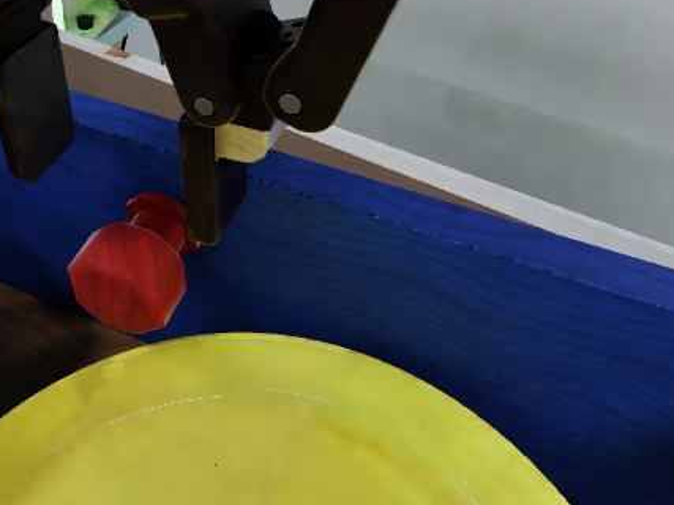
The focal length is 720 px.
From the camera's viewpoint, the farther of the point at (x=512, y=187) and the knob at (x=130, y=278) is the point at (x=512, y=187).
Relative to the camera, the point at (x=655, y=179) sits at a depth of 1.013m.
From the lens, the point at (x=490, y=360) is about 0.216m away.
